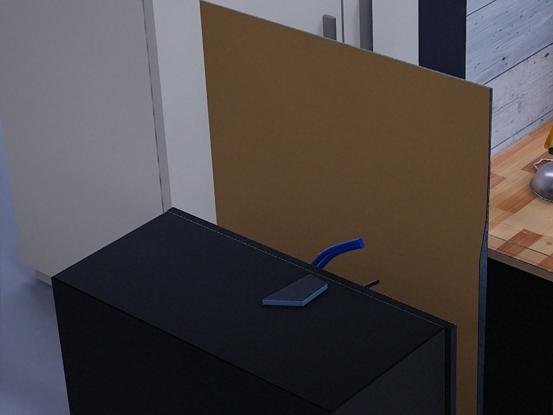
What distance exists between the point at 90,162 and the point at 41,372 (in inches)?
14.15

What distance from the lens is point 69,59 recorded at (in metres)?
2.533

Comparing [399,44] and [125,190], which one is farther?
[399,44]

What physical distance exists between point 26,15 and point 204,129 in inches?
13.55

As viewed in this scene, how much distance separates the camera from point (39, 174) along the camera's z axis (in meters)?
2.725

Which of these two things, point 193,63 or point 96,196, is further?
point 96,196

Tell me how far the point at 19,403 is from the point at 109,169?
405mm

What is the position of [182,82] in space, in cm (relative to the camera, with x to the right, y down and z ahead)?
(-14.4, -19.1, 244.7)

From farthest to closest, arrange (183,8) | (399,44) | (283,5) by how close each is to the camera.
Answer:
(399,44), (283,5), (183,8)

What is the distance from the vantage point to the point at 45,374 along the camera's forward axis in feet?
8.662

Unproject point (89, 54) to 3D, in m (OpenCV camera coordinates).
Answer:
(-0.291, -0.239, 2.493)

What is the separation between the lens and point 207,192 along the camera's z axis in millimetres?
2571

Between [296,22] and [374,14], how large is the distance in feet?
0.698

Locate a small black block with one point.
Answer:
[291,294]

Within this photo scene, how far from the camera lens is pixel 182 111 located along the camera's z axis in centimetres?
246.7

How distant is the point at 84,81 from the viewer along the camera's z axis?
8.307 feet

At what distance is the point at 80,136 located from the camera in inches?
102.37

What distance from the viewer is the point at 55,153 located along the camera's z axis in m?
2.667
